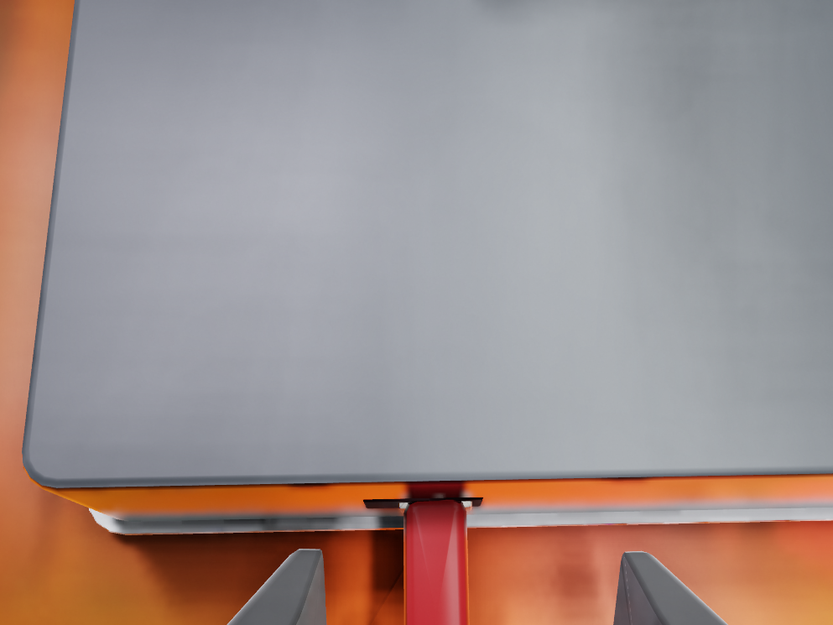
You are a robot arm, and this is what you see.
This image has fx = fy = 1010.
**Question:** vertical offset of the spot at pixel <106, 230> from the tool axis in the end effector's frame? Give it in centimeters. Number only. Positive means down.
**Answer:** -3.9

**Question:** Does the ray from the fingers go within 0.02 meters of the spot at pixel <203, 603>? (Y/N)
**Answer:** N.

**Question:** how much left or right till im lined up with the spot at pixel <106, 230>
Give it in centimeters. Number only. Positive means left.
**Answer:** +3.8

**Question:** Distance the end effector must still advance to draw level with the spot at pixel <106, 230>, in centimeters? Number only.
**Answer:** 1.2

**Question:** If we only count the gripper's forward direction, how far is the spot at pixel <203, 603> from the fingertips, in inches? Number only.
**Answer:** 0.3

